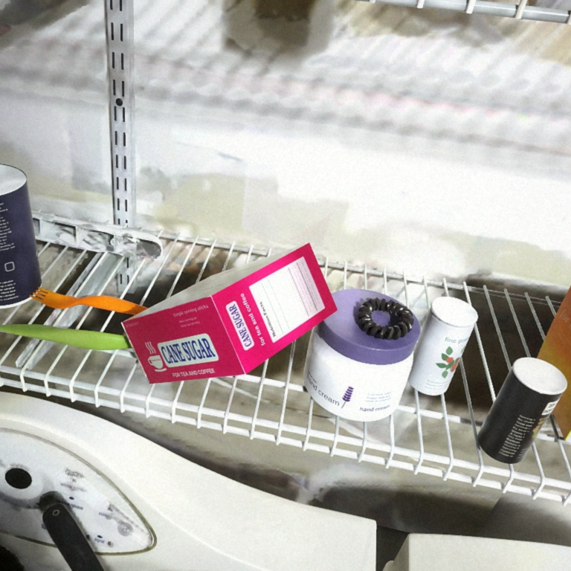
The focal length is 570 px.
Question: I'd like the distance from the camera to the small dark canister near (541,392). In millimetres, please.
Answer: About 438 millimeters

Question: In this image, which is closer: the dark blue canister near (3,236) or the pink box near (198,326)?
Answer: The pink box

Question: Check the length of the small dark canister near (541,392). In millimetres, please.
Answer: About 95 millimeters

